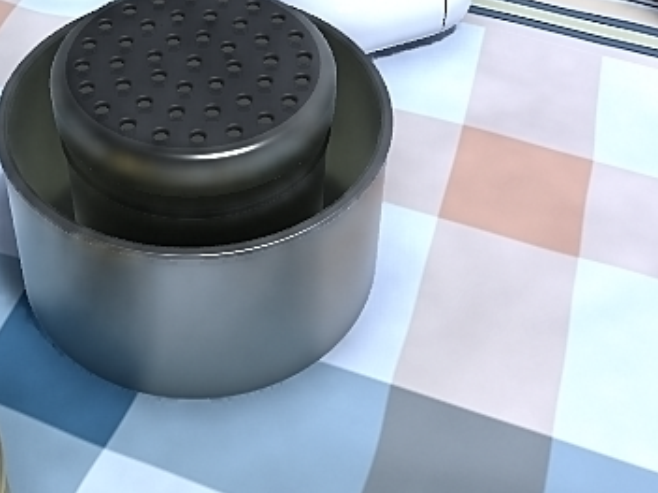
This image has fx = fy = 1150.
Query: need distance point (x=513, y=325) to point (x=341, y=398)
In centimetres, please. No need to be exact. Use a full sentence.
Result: In the real scene, point (x=513, y=325) and point (x=341, y=398) are separated by 4 centimetres, point to point.
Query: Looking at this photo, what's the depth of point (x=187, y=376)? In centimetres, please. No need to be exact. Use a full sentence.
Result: The z-distance from the camera to point (x=187, y=376) is 21 centimetres.
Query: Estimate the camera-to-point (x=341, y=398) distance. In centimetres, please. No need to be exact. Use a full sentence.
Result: The estimated depth of point (x=341, y=398) from the camera is 22 centimetres.
